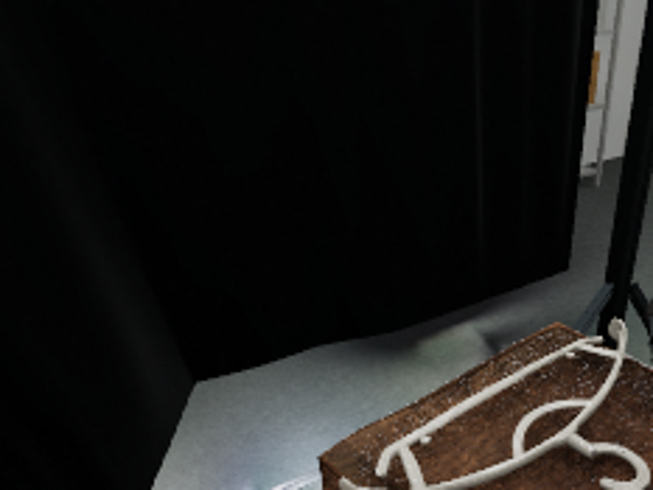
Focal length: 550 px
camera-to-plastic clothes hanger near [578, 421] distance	48cm
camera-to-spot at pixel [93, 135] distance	161cm
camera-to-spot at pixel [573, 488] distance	43cm
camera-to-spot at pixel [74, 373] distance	139cm
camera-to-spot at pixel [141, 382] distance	164cm
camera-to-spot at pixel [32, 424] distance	131cm
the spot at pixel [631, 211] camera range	162cm
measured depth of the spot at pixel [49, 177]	143cm
